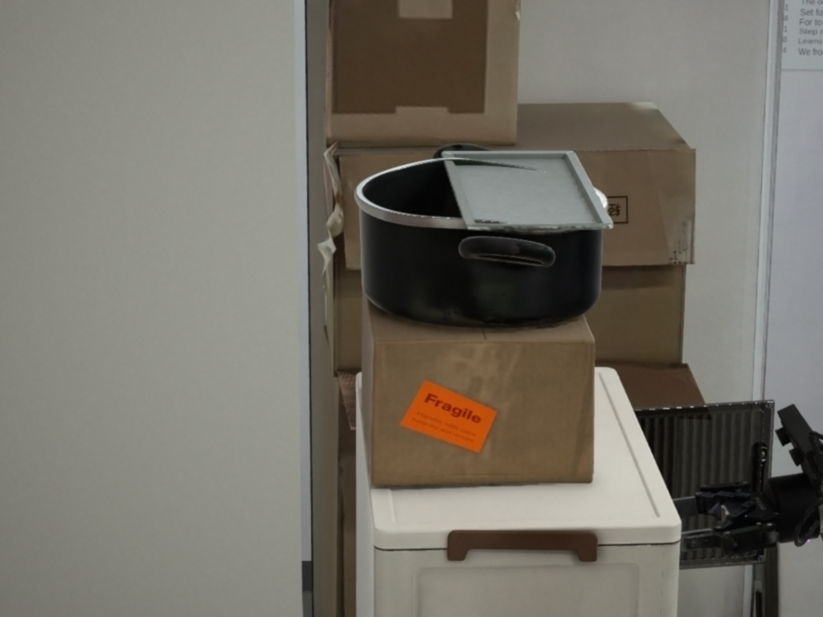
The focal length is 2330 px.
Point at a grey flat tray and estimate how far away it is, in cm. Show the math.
Location: (510, 198)
Opposite edges: (452, 190), (594, 190)
Apparent size = 594 - 452 = 142 px
Physical size: about 14.5 cm
Distance = focal length * physical size / apparent size = 2330 * 14.5 / 142 = 237.9 cm
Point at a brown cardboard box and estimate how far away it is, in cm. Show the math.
Location: (501, 432)
Opposite edges: (361, 386), (594, 386)
Apparent size = 594 - 361 = 233 px
Physical size: about 24.2 cm
Distance = focal length * physical size / apparent size = 2330 * 24.2 / 233 = 242.0 cm
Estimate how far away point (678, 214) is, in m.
3.382
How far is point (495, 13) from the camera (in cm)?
332.4
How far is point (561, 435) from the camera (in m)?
2.335
